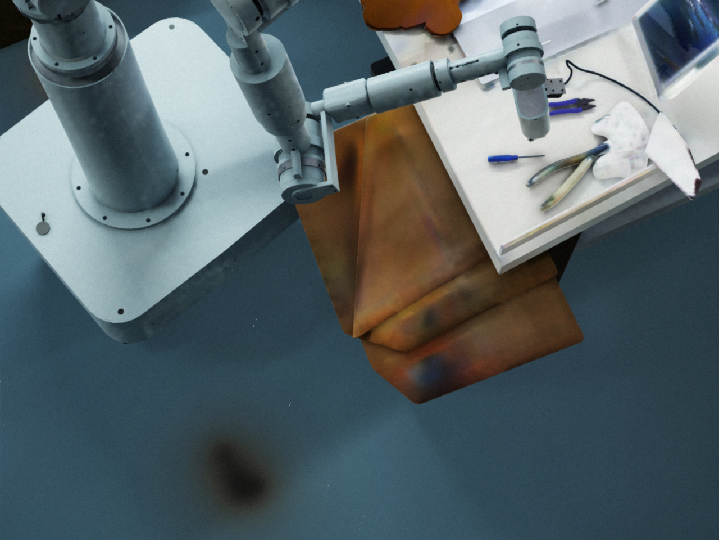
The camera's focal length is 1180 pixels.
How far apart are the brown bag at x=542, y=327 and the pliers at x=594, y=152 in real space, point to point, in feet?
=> 1.0
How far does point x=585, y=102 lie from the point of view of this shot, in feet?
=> 6.6
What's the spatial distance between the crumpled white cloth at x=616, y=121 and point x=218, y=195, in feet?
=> 2.7
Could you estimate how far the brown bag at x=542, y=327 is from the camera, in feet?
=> 6.6
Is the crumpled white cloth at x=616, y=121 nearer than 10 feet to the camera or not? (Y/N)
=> Y
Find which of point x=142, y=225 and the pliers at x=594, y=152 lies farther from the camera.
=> point x=142, y=225
